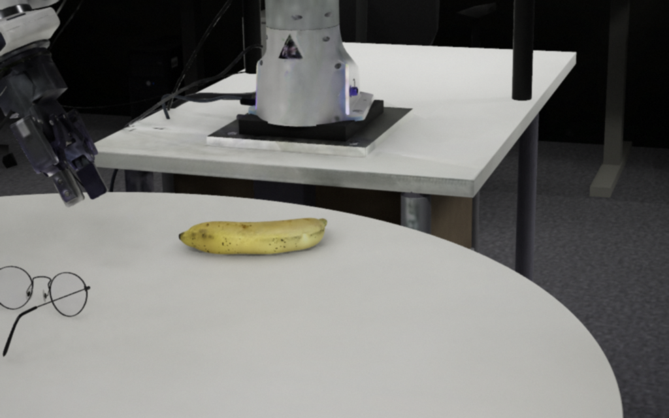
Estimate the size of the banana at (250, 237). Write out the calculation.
Real size ≈ 17.3 cm
Edges: (180, 240), (323, 234)
Apparent size = √((323 - 180)² + (240 - 234)²) = 143 px
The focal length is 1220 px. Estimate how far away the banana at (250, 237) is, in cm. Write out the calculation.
Distance from the camera = focal length × real size / apparent size = 1220 × 17.3 / 143 = 147.6 cm
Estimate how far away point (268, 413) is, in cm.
104.7
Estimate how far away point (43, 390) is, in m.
1.10
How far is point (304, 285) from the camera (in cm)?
134.7
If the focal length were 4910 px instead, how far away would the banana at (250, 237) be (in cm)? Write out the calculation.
Distance from the camera = focal length × real size / apparent size = 4910 × 17.3 / 143 = 594.0 cm
